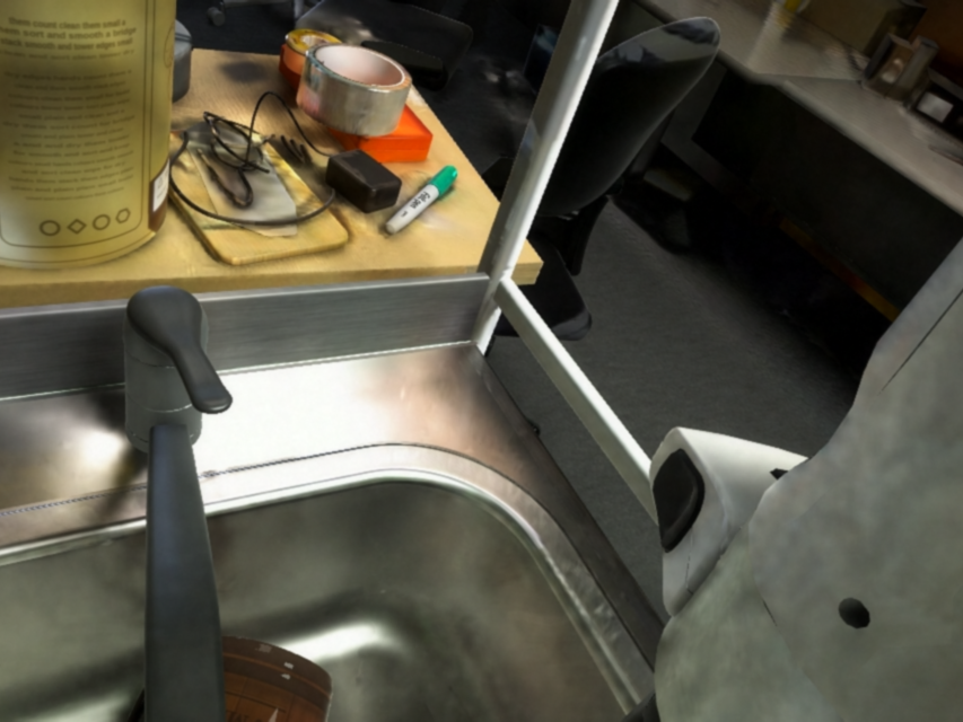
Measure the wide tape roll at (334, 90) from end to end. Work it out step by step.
Actual size: about 10.2 cm
Edge pixels: (301, 73), (404, 106)
Size in pixels = sqrt((404 - 301)^2 + (106 - 73)^2) = 108 px
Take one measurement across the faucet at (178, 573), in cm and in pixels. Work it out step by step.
Actual size: about 2.5 cm
Edge pixels: (145, 573), (214, 573)
Size in pixels = 214 - 145 = 69 px
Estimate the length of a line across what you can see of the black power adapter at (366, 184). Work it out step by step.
Actual size: about 7.2 cm
Edge pixels: (330, 156), (394, 205)
Size in pixels = sqrt((394 - 330)^2 + (205 - 156)^2) = 81 px
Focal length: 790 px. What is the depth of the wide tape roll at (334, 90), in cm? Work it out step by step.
Depth = focal length * actual size / size in pixels = 790 * 10.2 / 108 = 74.6 cm
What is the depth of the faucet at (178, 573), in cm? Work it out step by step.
Depth = focal length * actual size / size in pixels = 790 * 2.5 / 69 = 28.6 cm
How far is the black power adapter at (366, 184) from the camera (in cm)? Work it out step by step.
Depth = focal length * actual size / size in pixels = 790 * 7.2 / 81 = 70.2 cm
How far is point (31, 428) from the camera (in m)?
0.472
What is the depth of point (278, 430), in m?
0.520
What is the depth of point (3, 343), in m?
0.455
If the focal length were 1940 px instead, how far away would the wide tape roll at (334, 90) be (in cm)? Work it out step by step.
Depth = focal length * actual size / size in pixels = 1940 * 10.2 / 108 = 183.2 cm
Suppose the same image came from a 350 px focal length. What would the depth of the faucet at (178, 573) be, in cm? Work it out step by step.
Depth = focal length * actual size / size in pixels = 350 * 2.5 / 69 = 12.7 cm
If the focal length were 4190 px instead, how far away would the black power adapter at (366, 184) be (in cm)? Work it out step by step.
Depth = focal length * actual size / size in pixels = 4190 * 7.2 / 81 = 372.4 cm
